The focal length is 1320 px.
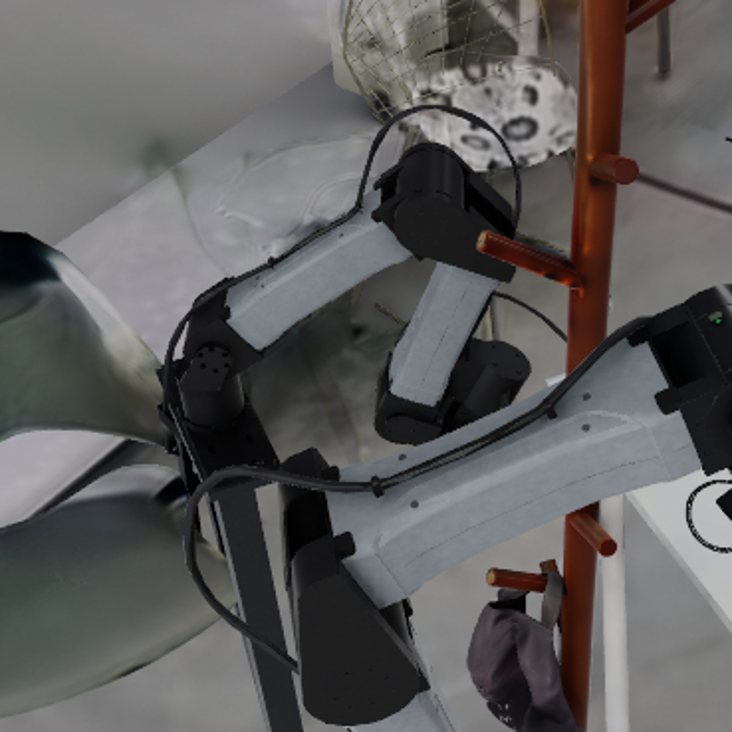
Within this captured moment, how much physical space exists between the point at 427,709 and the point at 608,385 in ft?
0.757

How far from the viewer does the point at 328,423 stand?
113.72 inches

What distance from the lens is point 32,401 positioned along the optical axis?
2.129 m

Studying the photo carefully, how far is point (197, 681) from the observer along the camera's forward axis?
7.838ft

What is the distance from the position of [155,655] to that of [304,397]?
44.45 inches

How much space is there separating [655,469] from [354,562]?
154 mm

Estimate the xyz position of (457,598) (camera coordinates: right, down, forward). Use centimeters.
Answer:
(17.3, 44.1, 248.6)

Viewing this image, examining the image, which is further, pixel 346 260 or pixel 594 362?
pixel 346 260

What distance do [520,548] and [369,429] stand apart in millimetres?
472

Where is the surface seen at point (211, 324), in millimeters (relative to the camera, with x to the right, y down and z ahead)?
(-146, -38, 1294)

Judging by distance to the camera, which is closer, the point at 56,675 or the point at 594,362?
the point at 594,362

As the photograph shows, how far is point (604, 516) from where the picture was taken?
1.199 m

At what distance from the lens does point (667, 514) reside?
63.42 inches

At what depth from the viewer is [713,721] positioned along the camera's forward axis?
2.224m

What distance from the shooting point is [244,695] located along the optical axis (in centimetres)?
235.6

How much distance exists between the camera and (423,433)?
136.5 cm
